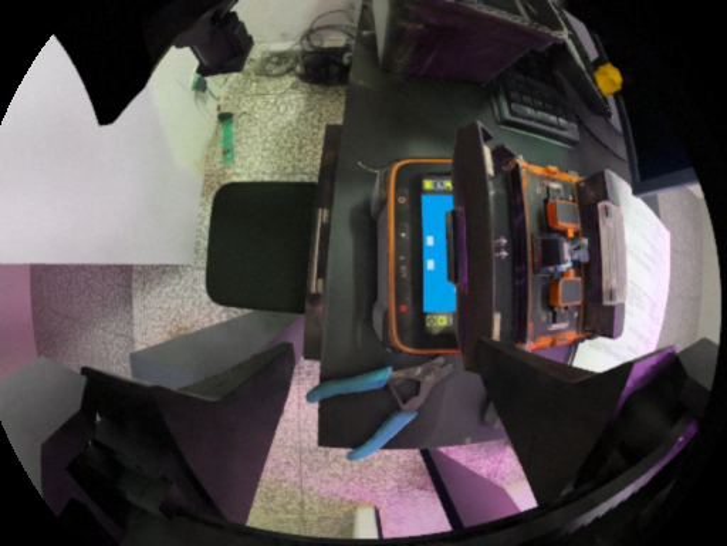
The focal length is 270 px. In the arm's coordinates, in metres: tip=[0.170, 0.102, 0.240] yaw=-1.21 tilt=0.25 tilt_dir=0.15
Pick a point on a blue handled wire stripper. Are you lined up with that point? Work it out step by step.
Blue handled wire stripper: at (430, 370)
Where the gripper would land: (365, 312)
Gap right in the image ≈ 0.062 m
Gap up in the image ≈ -0.059 m
Image right, in the arm's axes = (cos(yaw), sin(yaw)) = (cos(-1.21), sin(-1.21)) = (0.353, -0.936)
Image up, in the arm's axes = (-sin(yaw), cos(yaw)) = (0.936, 0.353)
Move = gap right × image right + gap up × image up = 0.062 × (0.353, -0.936) + (-0.059) × (0.936, 0.353) = (-0.033, -0.079) m
Goal = tip + move = (0.170, 0.102) + (-0.033, -0.079) = (0.137, 0.023) m
Distance to move = √((-0.033)² + (-0.079)²) = 0.086 m
Lined up (within 0.02 m)? 0.086 ≥ 0.02, so no
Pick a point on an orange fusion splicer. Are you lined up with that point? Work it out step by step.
Orange fusion splicer: at (449, 232)
Where the gripper would land: (365, 312)
Gap right in the image ≈ 0.038 m
Gap up in the image ≈ 0.055 m
Image right, in the arm's axes = (cos(yaw), sin(yaw)) = (cos(-1.21), sin(-1.21)) = (0.353, -0.936)
Image up, in the arm's axes = (-sin(yaw), cos(yaw)) = (0.936, 0.353)
Move = gap right × image right + gap up × image up = 0.038 × (0.353, -0.936) + 0.055 × (0.936, 0.353) = (0.065, -0.016) m
Goal = tip + move = (0.170, 0.102) + (0.065, -0.016) = (0.235, 0.086) m
Distance to move = √(0.065² + (-0.016)²) = 0.067 m
Lined up (within 0.02 m)? 0.067 ≥ 0.02, so no
